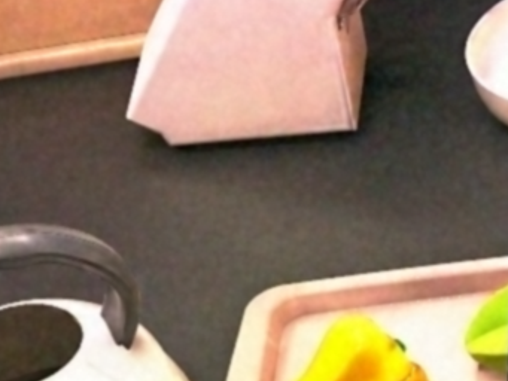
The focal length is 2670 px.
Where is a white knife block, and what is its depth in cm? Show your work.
Location: (245, 0)
Edge pixels: (149, 28), (364, 33)
Span in pixels = √((364 - 149)² + (33 - 28)²) = 215 px
Actual span ≈ 10.2 cm
Depth = focal length × actual span / span in pixels = 2670 × 10.2 / 215 = 126.7 cm
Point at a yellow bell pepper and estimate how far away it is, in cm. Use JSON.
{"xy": [349, 372], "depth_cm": 104.5}
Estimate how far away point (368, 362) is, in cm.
104.5
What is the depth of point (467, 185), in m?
1.21
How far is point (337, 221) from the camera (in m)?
1.20
